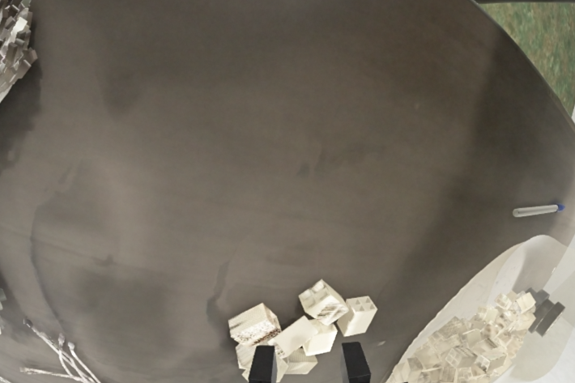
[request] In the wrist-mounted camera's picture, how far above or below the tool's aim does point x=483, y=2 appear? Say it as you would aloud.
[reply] Up: twenty-three centimetres
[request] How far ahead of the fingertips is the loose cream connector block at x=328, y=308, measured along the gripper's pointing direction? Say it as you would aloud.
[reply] Five centimetres
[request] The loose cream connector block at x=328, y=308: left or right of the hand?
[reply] Right
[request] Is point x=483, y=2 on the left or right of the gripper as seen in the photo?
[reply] Right
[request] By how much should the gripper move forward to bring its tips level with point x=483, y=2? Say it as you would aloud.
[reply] Fifteen centimetres
